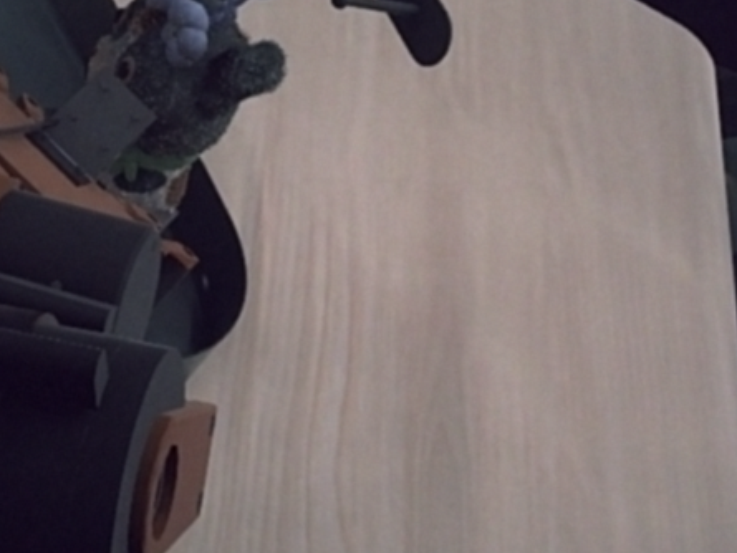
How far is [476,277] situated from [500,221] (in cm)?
5.3

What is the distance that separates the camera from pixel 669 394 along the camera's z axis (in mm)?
1560

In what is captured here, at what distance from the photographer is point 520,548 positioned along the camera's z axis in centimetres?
141.6

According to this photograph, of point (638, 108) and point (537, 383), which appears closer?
point (537, 383)

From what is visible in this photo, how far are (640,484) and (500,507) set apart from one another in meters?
0.099

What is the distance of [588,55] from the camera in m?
1.724

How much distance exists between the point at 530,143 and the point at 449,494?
0.280 metres

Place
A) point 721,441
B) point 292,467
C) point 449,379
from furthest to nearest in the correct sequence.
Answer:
point 721,441 > point 449,379 > point 292,467

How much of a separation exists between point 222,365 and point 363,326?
97mm

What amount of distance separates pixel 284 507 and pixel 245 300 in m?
0.115

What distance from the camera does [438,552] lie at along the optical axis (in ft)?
4.532

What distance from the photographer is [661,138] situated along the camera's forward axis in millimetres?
1712

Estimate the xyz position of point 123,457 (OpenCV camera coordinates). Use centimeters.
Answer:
(-4.8, 3.6, 63.4)

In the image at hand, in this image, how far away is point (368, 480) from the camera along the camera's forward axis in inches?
54.54

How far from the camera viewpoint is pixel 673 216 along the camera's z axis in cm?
166.8

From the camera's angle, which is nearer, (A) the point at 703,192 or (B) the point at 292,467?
(B) the point at 292,467

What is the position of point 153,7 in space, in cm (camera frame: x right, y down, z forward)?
(-8.3, -10.4, 124.6)

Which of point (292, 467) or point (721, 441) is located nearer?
point (292, 467)

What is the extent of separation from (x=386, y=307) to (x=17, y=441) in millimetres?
841

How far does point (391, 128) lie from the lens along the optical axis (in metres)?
1.570

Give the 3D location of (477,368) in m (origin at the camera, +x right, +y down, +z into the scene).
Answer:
(0.050, 0.042, 1.484)

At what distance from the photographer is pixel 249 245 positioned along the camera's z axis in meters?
1.444

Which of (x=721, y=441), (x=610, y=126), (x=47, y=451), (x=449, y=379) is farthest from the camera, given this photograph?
(x=610, y=126)
